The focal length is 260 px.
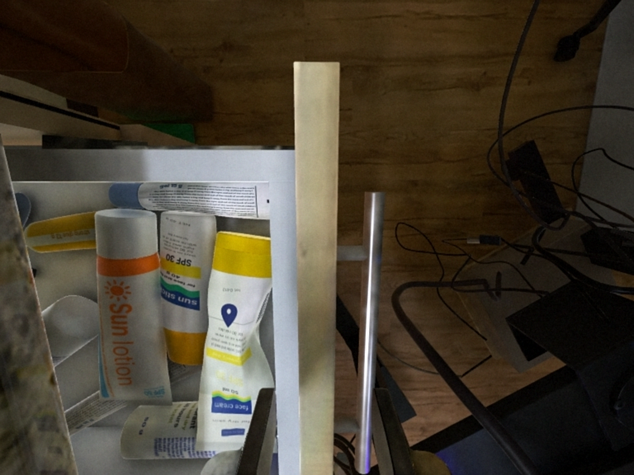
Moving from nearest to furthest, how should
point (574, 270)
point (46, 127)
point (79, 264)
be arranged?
point (46, 127) → point (79, 264) → point (574, 270)

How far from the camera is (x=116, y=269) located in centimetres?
16.5

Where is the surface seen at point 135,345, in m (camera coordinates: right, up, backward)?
(-0.129, -0.077, -0.185)

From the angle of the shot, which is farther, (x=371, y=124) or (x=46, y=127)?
(x=371, y=124)

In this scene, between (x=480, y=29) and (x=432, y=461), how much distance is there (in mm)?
1110

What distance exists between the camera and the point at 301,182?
0.354 feet

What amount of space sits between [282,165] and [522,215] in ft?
3.552

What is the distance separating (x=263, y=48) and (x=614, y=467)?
1.054 meters

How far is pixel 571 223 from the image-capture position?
2.461ft

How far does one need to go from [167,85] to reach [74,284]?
1.750 ft

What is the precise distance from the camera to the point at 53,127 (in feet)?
0.523

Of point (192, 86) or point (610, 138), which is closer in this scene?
point (192, 86)

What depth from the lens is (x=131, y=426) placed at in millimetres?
197

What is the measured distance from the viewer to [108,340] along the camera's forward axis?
180 mm

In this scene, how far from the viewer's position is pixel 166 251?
180 mm

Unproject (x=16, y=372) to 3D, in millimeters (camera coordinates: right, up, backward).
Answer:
(-111, -50, -96)

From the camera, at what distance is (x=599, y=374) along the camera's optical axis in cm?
21.3
